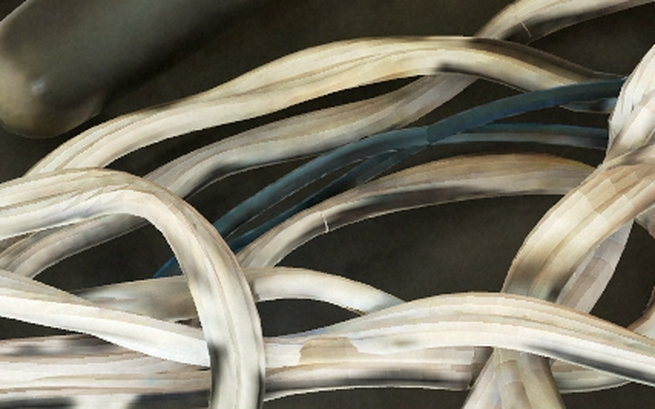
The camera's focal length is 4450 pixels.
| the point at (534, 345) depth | 54.8 cm |
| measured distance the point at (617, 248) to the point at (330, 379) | 4.4 cm |
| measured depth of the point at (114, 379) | 60.1 cm |
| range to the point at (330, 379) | 56.8 cm |
